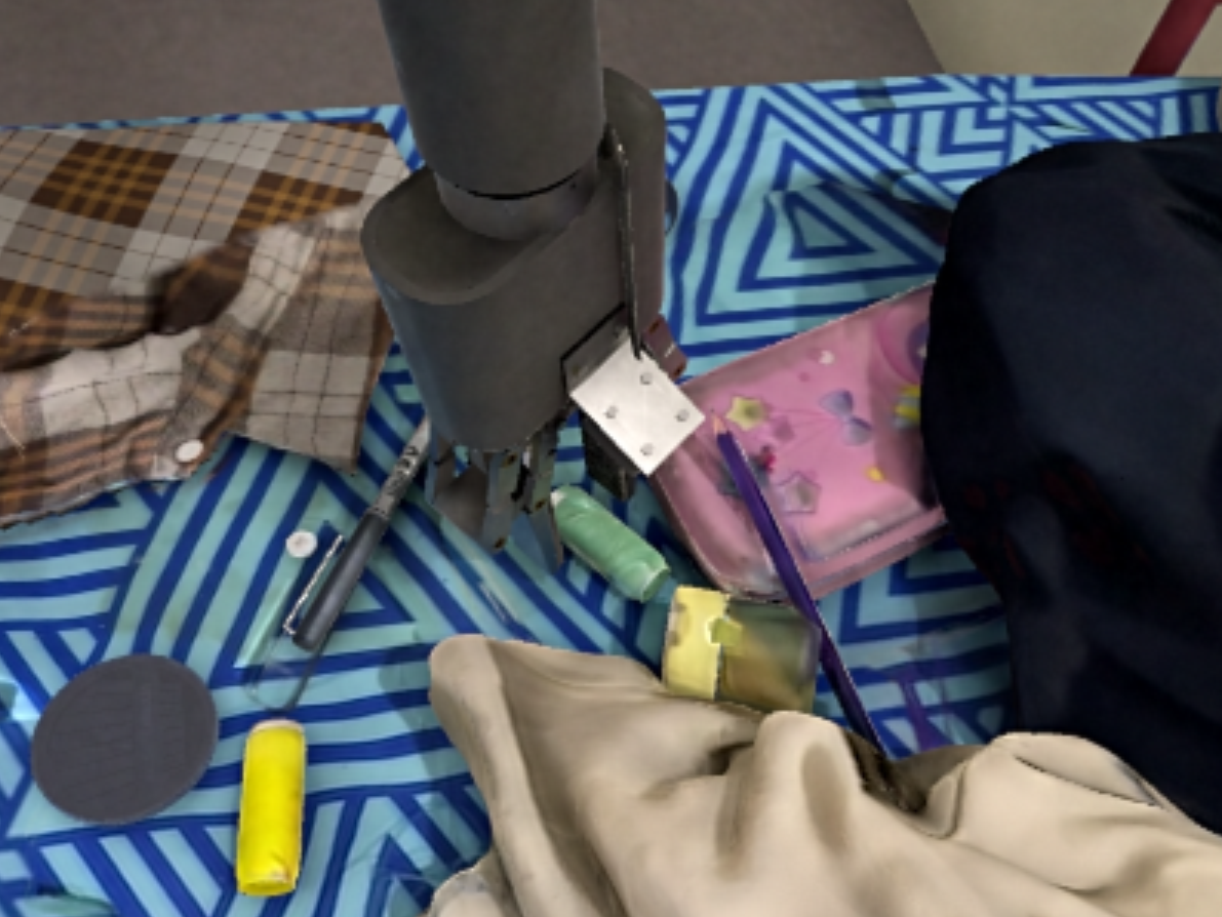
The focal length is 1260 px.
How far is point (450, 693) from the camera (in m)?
0.442
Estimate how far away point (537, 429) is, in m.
0.385
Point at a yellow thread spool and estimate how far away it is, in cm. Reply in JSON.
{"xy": [269, 856], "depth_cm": 42.5}
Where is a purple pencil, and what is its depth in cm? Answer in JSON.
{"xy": [789, 580], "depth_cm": 47.6}
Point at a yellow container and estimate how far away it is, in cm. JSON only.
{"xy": [694, 650], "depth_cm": 46.3}
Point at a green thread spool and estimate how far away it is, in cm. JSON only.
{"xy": [595, 543], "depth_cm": 50.7}
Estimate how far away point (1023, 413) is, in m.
0.446
